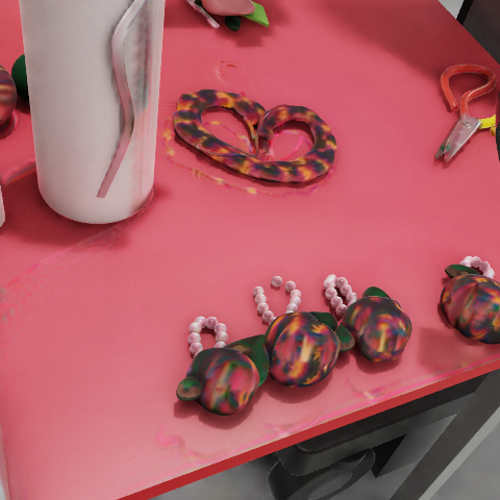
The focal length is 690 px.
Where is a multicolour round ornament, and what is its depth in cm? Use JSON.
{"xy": [309, 361], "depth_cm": 43.8}
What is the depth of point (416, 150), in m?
0.658
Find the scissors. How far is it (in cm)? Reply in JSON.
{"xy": [451, 142], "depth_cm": 66.4}
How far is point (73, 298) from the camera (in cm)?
46.0
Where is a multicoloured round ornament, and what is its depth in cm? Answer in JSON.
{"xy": [210, 373], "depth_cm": 41.5}
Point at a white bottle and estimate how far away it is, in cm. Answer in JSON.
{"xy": [106, 43], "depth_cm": 39.4}
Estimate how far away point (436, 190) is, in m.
0.627
